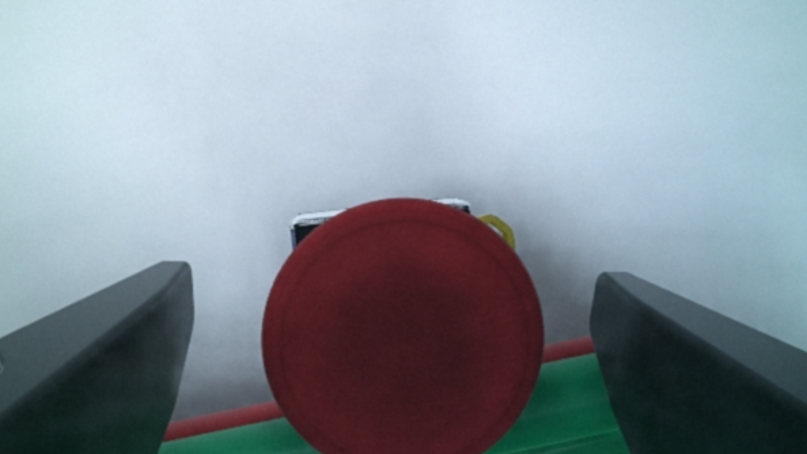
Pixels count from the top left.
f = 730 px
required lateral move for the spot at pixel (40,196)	left
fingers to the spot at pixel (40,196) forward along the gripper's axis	5.9 cm
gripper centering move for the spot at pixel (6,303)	8.6 cm to the left; 2.8 cm down
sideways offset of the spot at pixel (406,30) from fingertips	0.6 cm to the right
